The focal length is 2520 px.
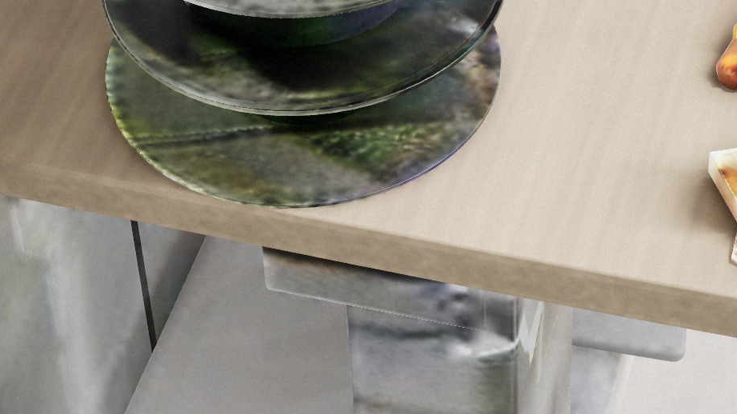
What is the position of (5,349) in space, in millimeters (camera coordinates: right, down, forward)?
(-217, 85, 1506)

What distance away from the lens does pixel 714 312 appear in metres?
1.199

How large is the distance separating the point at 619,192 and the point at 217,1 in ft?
0.757

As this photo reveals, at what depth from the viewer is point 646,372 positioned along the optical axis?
1.844 m

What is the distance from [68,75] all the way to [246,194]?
134mm

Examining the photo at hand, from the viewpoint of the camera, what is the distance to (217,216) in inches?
49.41

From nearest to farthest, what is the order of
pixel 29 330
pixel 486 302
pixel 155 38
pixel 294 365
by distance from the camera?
1. pixel 155 38
2. pixel 486 302
3. pixel 29 330
4. pixel 294 365

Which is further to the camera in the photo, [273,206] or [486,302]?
[486,302]

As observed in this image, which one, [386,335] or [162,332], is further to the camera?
[162,332]

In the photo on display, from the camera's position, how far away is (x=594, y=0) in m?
1.333

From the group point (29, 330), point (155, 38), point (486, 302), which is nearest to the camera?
point (155, 38)

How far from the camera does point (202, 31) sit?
1222mm

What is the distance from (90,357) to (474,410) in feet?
1.191

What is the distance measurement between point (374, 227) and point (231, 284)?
0.524 m

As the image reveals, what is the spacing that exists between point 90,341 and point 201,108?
40.9 cm

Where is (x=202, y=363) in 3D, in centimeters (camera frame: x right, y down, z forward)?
(-11.2, 10.5, 169.2)

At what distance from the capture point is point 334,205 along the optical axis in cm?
123.8

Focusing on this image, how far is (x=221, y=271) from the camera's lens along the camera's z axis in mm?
1749

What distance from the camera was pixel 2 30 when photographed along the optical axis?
1.337 meters

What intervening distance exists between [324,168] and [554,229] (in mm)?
120

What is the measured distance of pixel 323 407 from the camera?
5.452 feet

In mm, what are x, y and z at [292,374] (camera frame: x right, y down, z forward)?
(-51, 112, 1682)
